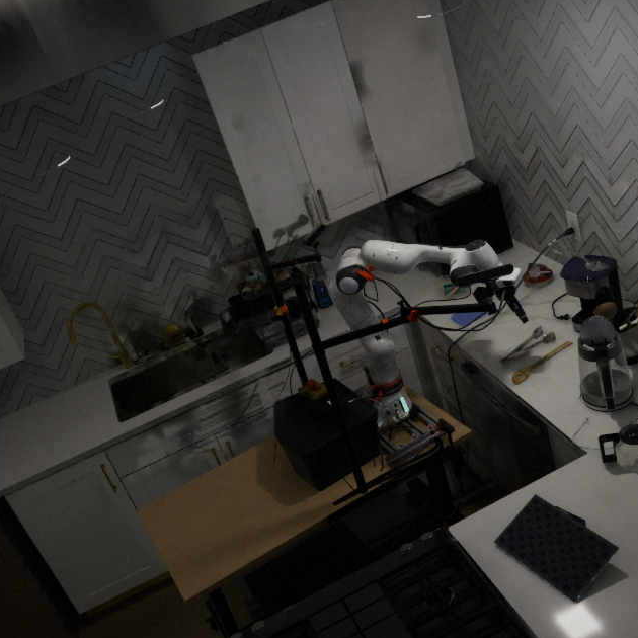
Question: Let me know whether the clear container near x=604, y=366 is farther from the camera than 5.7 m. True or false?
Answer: false

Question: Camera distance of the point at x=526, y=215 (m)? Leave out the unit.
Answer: 3.76

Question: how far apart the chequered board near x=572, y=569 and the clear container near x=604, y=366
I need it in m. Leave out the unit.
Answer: 0.69

